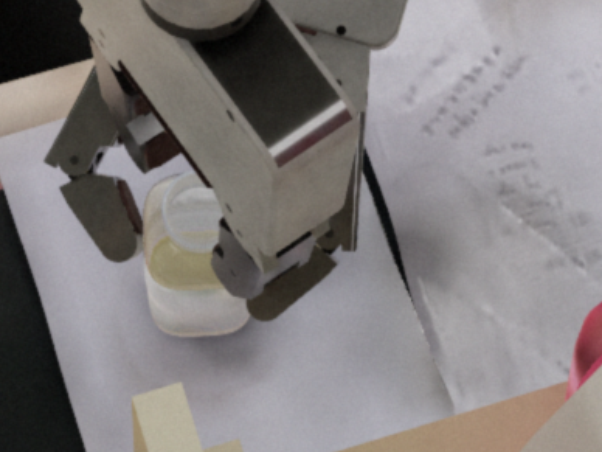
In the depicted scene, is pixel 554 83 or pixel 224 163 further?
pixel 554 83

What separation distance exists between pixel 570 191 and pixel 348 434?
0.203m

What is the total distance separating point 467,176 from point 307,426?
18.2 cm

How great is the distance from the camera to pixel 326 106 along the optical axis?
73.8 centimetres

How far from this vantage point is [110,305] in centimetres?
119.1

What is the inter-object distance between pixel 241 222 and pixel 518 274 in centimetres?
39.1

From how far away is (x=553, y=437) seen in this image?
0.538m

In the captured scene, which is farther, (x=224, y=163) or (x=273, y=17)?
(x=224, y=163)

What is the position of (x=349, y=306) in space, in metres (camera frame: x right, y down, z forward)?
(0.029, 0.048, 1.196)

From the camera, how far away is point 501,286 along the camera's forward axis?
47.36 inches

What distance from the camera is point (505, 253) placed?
1209mm

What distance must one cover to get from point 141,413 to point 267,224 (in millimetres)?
377

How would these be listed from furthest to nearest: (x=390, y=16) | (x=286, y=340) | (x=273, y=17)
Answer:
(x=286, y=340)
(x=390, y=16)
(x=273, y=17)

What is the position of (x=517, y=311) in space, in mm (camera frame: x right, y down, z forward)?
(129, 51, 1199)

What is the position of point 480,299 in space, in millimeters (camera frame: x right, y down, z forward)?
(107, 44, 1200)

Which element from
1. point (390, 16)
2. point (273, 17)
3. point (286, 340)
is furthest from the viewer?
point (286, 340)

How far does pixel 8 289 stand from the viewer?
1.194 meters

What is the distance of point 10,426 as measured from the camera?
1171 mm

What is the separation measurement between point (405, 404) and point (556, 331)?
101 mm

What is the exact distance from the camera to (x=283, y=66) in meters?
0.741

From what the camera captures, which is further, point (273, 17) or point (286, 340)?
point (286, 340)

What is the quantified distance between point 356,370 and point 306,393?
0.107 ft

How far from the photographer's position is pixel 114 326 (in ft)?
3.897
